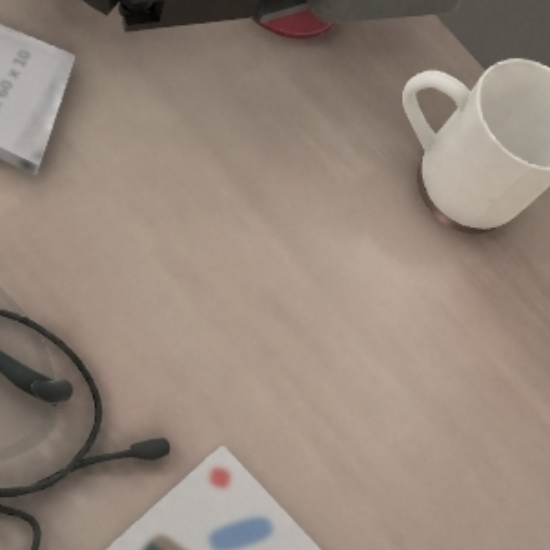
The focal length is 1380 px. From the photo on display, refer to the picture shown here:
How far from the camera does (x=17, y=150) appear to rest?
885 millimetres

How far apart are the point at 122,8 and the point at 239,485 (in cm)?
31.5

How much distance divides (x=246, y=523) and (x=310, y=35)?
372mm

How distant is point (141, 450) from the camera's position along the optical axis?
0.828m

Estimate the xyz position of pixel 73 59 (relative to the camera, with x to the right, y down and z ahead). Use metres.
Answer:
(-0.135, -0.145, 0.927)

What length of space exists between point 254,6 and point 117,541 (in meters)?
0.355

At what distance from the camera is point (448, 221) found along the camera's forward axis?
97.9 centimetres

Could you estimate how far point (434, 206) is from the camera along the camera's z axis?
0.980 m

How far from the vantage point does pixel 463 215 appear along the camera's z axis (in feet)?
3.155

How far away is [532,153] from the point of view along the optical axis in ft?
3.229

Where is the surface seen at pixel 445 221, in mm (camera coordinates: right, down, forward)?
(122, -38, 981)

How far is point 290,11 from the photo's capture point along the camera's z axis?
93.5 centimetres

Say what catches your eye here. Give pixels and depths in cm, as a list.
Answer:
- small white box (20,79): 90.8 cm
- white mug (516,133): 98.9 cm

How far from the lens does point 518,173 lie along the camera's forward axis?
2.954ft
